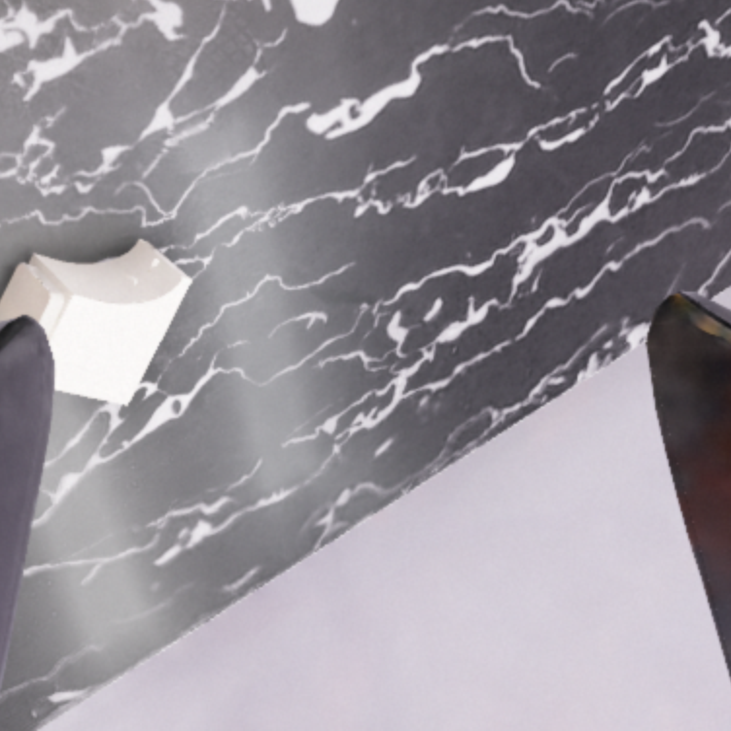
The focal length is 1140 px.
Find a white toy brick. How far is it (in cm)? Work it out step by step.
Location: (115, 315)
Opposite edges: (15, 271), (159, 345)
Apparent size = sqrt((159 - 15)^2 + (345 - 271)^2) = 162 px
Real size ≈ 5.2 cm
Distance = focal length * real size / apparent size = 1140 * 5.2 / 162 = 36.6 cm
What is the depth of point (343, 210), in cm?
44.4
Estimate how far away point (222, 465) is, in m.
0.463
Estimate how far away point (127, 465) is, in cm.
43.3
